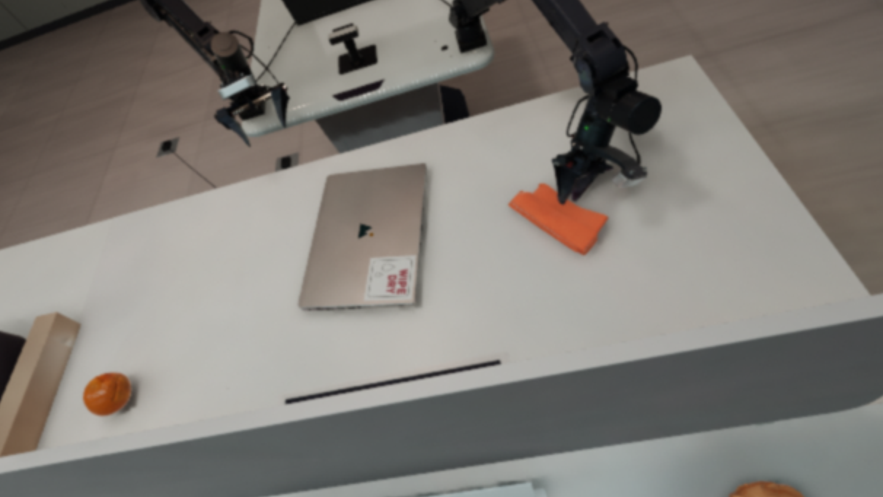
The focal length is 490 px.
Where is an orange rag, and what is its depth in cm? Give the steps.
Position in the image: (573, 232)
Edges: (517, 195), (597, 237)
Size in the image = sqrt((597 - 517)**2 + (237 - 195)**2) = 90 px
Real size ~ 15.4 cm
Distance = focal length * real size / size in the image = 490 * 15.4 / 90 = 83.8 cm
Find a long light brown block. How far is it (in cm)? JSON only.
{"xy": [24, 401], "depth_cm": 92.6}
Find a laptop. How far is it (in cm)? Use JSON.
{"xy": [388, 235], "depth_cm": 94.5}
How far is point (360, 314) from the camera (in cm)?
89.2
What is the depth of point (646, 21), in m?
2.18
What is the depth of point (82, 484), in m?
0.58
